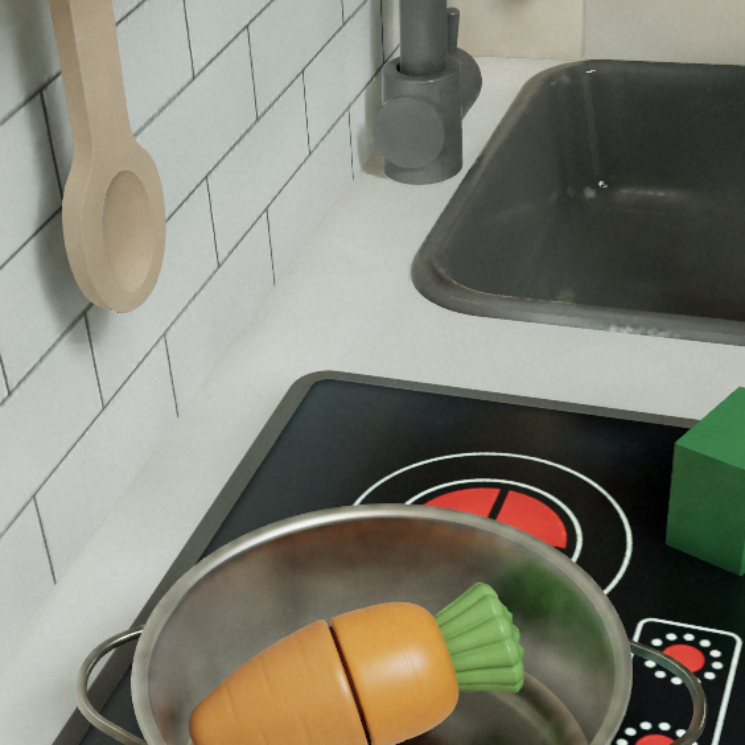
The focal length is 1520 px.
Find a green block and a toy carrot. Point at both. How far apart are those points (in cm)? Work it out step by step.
Green block: pixel (743, 511), depth ≈ 44.2 cm
Toy carrot: pixel (270, 691), depth ≈ 39.7 cm
Offset across the image ≈ 14.8 cm
Depth offset = 44.2 - 39.7 = 4.5 cm
Total distance = √(offset across the image² + depth offset²) = √(14.8² + 4.5²) = 15.5 cm
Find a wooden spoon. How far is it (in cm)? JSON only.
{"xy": [99, 230], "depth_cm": 43.2}
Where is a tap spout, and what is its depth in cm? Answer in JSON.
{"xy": [419, 41], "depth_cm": 65.4}
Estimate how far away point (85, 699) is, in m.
0.391
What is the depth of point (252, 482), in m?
0.523
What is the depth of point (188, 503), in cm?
52.5
